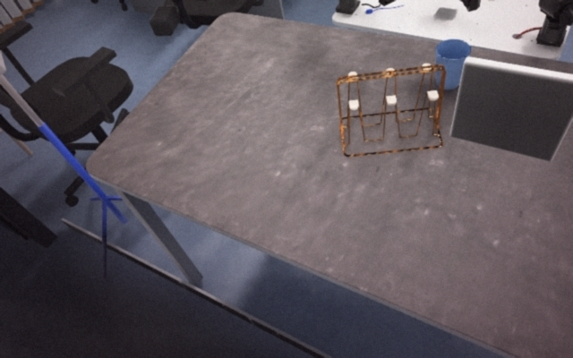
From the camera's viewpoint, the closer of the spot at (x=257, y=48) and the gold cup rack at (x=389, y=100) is the gold cup rack at (x=389, y=100).
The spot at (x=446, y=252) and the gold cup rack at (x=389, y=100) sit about 1.1ft from each other.
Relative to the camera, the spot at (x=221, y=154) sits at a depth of 3.7ft.
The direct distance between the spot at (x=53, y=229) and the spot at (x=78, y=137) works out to 1.9ft.
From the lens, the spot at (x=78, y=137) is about 5.8ft away.
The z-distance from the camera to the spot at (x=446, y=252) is 2.8ft.
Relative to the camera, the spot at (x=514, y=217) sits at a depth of 2.9ft.
